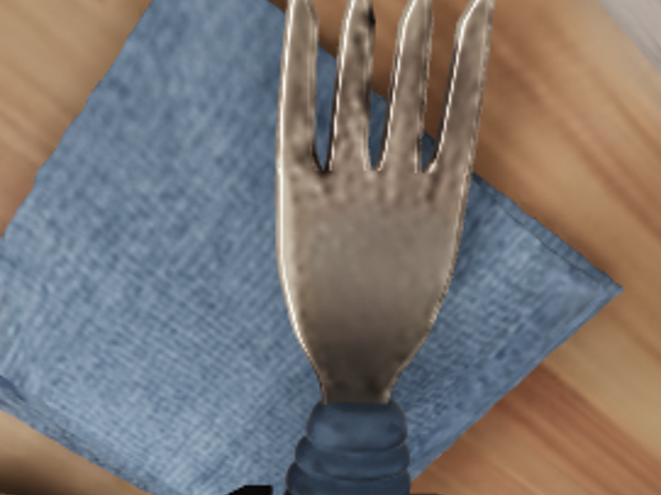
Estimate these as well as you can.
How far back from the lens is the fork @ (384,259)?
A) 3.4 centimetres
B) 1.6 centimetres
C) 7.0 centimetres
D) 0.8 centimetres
C) 7.0 centimetres
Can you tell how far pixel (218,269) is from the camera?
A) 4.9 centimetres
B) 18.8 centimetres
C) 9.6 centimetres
C) 9.6 centimetres
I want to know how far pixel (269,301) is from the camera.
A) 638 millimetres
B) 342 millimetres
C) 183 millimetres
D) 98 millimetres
D) 98 millimetres
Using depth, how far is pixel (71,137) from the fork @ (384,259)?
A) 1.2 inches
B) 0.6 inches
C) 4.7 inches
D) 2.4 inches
D) 2.4 inches
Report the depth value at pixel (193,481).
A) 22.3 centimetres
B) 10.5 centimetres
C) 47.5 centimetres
B) 10.5 centimetres
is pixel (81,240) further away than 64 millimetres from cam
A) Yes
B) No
A) Yes
